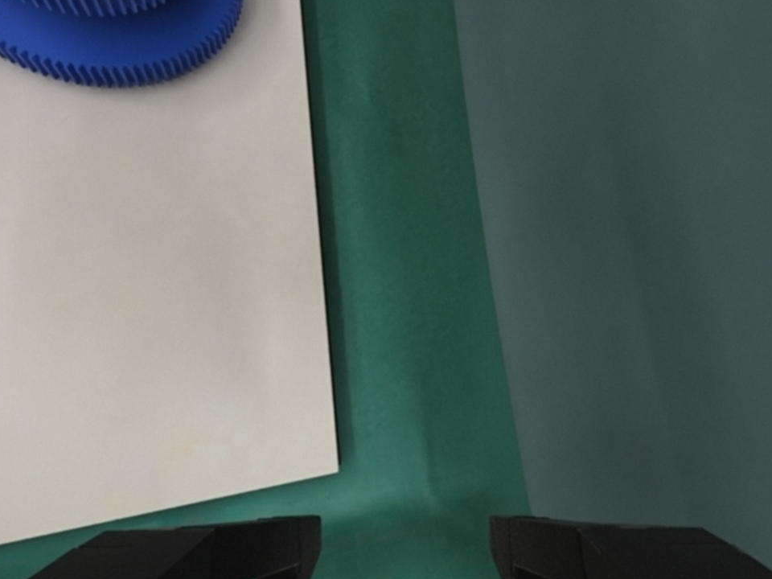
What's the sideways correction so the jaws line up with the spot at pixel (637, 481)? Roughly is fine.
Right: 12 cm

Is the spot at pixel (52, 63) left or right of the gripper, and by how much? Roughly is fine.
Left: 17 cm

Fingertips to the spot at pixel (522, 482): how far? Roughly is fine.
17 cm

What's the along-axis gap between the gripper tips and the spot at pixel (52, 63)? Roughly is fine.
4 cm

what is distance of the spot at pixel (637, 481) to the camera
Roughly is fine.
21 cm

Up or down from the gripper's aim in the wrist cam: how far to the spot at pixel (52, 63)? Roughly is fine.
Up: 19 cm

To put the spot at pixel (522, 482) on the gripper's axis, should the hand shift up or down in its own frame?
Down

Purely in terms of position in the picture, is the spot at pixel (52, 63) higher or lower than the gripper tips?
Higher

